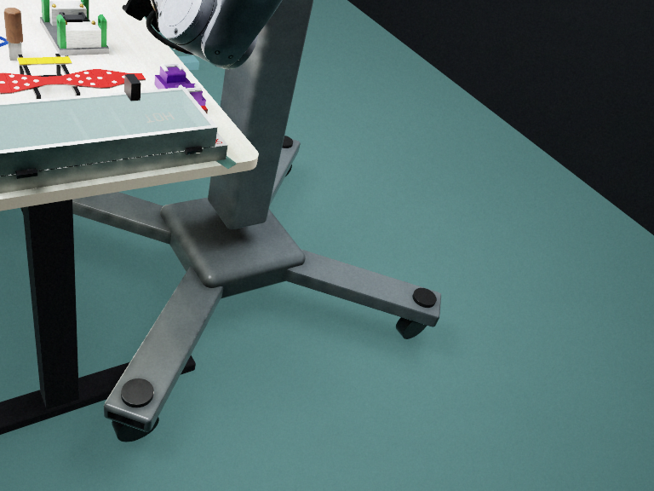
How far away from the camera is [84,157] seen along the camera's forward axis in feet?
2.682

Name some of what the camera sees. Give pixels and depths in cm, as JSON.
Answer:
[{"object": "jig", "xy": [77, 25], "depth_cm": 107.8}, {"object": "hotplate", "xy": [100, 120], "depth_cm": 85.1}]

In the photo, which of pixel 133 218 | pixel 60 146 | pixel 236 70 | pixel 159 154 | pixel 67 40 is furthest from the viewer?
pixel 133 218

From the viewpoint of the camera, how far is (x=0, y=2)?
1170 mm

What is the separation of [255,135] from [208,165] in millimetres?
338

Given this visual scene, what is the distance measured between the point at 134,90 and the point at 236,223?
529 millimetres

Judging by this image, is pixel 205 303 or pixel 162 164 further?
pixel 205 303

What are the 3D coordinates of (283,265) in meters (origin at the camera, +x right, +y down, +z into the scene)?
(-0.101, 0.046, 1.451)

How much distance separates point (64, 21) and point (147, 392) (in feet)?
2.117

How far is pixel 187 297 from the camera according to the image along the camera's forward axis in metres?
1.329

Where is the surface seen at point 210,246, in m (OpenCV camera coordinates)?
(-0.262, 0.003, 1.425)

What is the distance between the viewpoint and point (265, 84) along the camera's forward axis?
3.891 ft

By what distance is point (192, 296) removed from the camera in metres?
1.334

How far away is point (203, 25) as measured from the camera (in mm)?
696

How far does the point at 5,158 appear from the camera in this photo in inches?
29.85

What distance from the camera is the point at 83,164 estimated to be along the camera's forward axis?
82.4 cm

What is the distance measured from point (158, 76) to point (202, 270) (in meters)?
0.458

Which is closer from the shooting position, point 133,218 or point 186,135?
point 186,135
